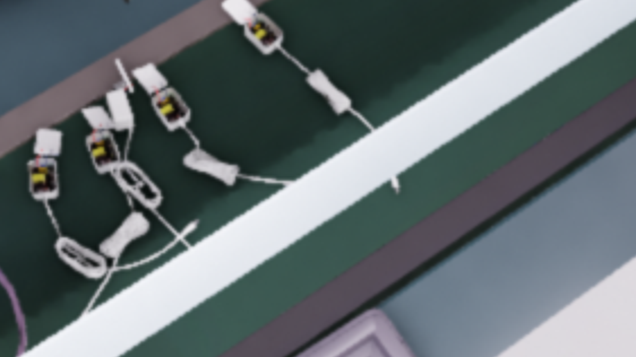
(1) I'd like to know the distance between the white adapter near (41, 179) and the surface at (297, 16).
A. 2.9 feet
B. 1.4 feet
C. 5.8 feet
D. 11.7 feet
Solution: B
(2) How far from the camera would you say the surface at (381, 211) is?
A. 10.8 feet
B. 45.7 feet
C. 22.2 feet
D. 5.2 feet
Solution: D
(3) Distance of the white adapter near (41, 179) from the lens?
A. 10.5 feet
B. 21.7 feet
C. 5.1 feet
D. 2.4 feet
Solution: C
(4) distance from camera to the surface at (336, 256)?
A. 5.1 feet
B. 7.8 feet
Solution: A
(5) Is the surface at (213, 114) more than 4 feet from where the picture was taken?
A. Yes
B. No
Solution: A
